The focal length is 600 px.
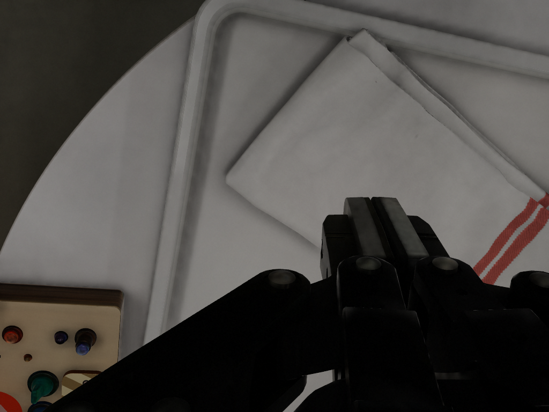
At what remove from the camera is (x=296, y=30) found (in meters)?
0.423

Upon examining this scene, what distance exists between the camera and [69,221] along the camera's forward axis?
0.450 meters

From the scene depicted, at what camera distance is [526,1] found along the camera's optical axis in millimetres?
442

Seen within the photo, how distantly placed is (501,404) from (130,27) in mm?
1113

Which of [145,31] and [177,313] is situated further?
[145,31]

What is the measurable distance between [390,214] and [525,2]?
0.363 m

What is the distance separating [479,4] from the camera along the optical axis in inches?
17.23

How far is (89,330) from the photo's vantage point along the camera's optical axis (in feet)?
1.471

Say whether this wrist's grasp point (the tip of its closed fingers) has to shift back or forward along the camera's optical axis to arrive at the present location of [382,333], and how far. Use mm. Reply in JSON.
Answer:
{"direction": "back", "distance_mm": 74}

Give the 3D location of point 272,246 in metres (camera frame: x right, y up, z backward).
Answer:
(-0.002, -0.032, -0.474)

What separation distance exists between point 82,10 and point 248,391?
110.0 centimetres

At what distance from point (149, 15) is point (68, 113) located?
23.9 cm

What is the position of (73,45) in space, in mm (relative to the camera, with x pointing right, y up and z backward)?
(-367, 293, -1098)

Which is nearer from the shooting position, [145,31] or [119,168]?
[119,168]

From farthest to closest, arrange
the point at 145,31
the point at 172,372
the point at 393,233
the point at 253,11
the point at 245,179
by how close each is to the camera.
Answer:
1. the point at 145,31
2. the point at 245,179
3. the point at 253,11
4. the point at 393,233
5. the point at 172,372

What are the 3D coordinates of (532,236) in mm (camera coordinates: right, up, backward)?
(210, -25, -489)

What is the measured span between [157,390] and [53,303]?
38.2 centimetres

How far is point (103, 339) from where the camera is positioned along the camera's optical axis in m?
0.455

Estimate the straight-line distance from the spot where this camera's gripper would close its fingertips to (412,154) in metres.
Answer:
0.293

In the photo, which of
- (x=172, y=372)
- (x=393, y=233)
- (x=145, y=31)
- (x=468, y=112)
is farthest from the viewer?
(x=145, y=31)

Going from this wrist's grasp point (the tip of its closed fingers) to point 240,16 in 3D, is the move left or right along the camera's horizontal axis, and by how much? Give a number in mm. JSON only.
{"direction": "left", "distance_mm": 49}

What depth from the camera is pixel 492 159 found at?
1.525ft

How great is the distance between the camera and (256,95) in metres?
0.434

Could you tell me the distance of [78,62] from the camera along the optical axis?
1.109m

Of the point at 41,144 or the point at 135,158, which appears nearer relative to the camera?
the point at 135,158

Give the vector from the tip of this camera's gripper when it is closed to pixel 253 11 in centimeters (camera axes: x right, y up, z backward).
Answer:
(-4.0, 13.6, -23.0)

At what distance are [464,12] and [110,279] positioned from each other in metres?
0.335
